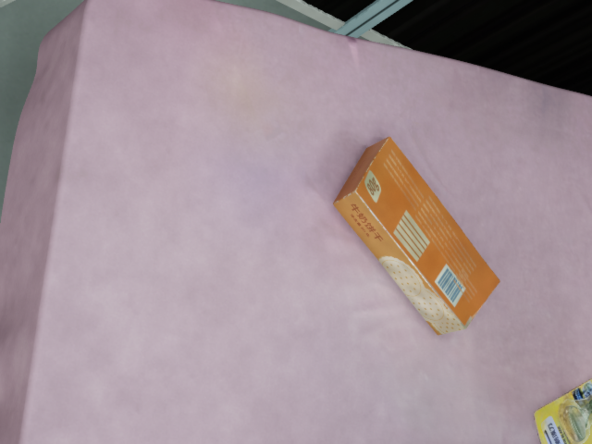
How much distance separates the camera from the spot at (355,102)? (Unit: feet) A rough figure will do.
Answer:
4
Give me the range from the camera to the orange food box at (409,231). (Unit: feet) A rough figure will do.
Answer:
4
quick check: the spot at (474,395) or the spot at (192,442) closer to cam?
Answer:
spot at (192,442)
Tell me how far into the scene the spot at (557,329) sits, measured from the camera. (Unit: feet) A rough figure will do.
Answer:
5
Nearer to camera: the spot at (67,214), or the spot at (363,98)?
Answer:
spot at (67,214)
